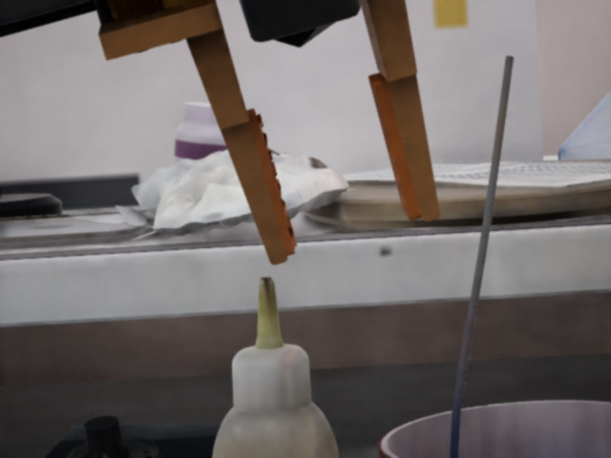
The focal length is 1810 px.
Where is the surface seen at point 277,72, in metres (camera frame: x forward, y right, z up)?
(0.734, -0.011, 0.063)

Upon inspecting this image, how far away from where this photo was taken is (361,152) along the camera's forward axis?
736 mm

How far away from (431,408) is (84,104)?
20.8cm

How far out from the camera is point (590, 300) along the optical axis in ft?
3.014

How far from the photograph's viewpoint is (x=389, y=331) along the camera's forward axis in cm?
92.7

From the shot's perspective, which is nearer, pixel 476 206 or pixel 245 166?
pixel 245 166

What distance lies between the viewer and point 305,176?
1.917 ft

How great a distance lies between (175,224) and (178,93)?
17.3cm

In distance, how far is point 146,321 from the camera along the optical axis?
3.064ft

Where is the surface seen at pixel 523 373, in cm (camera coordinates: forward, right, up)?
(87.7, 10.6, -7.0)

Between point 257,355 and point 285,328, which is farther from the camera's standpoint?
point 285,328

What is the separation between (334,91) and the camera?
73.4cm

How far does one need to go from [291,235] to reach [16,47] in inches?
13.15

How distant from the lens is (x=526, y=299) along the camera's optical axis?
36.25 inches

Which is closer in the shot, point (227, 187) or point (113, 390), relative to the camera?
point (227, 187)

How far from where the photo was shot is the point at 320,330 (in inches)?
36.57

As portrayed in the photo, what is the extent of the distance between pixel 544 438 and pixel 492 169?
82 mm

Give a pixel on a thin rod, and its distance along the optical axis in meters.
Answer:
(505, 93), 0.547 meters

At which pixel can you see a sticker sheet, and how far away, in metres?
(513, 174), 0.634 metres
